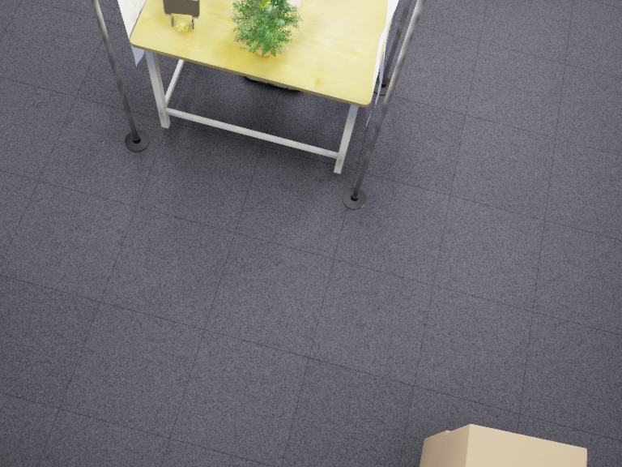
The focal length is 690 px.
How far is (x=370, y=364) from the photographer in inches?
126.45

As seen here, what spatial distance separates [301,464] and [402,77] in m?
2.096

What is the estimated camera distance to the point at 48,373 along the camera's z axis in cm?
307.6

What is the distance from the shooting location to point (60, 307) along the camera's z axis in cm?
318.8

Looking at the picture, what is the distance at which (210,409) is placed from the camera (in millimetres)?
3077

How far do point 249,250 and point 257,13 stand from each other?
1.179m

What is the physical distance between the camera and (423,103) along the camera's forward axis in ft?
12.339

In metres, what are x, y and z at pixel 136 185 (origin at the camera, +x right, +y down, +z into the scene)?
(-0.866, -0.239, 3.443)

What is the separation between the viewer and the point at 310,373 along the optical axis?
3.174 meters

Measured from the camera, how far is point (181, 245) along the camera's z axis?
10.983ft

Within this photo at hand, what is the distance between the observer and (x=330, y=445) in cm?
306.4

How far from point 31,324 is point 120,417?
595mm

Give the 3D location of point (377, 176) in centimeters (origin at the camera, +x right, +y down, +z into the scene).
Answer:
(34.4, -29.4, 357.4)

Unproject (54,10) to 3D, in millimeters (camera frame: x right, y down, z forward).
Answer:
(-1397, -1216, 3782)

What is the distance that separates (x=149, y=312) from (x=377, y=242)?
1144 mm

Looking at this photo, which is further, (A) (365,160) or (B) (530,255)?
(B) (530,255)

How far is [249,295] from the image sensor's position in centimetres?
328.4

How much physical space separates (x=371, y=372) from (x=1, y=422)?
1.634m

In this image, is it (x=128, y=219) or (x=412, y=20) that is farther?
(x=128, y=219)

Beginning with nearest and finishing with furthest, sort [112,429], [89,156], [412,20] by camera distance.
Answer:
[412,20] → [112,429] → [89,156]

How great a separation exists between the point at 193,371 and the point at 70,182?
112.6 centimetres

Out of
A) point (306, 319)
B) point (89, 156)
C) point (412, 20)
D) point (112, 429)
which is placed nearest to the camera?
point (412, 20)

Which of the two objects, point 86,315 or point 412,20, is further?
point 86,315
